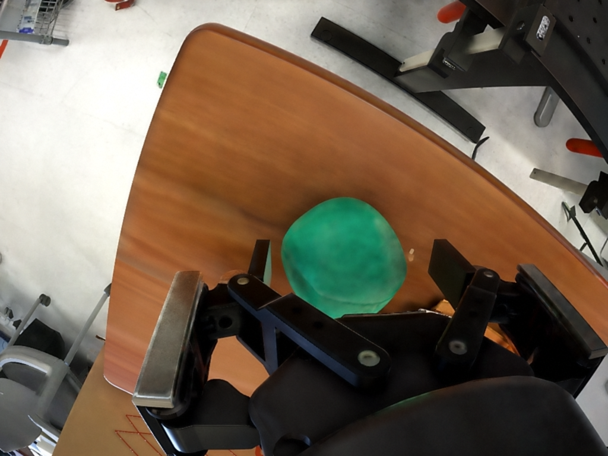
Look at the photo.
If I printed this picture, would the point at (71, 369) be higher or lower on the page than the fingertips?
Lower
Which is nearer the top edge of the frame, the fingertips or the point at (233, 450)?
The fingertips
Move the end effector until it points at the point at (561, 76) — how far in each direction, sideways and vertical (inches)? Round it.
Right: 7 inches and up: 5 inches
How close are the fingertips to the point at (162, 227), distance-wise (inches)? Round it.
5 inches
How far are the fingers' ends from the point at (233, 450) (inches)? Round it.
12 inches
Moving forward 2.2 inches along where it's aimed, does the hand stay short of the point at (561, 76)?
No
